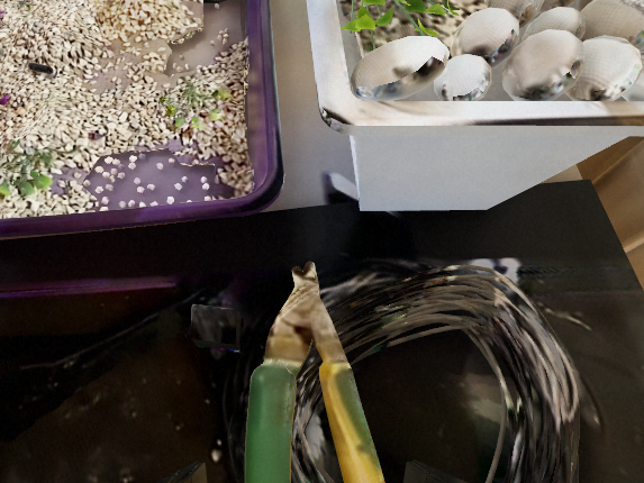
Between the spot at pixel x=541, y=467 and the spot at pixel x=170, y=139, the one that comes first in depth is the spot at pixel x=541, y=467.
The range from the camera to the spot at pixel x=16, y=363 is 20.1 centimetres.
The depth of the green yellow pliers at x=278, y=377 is 17.5 centimetres.
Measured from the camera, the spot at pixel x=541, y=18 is 16.2 centimetres away.
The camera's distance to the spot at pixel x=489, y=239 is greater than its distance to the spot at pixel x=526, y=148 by 7.0 centimetres.
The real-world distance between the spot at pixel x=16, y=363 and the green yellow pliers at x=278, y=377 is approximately 14.0 centimetres.
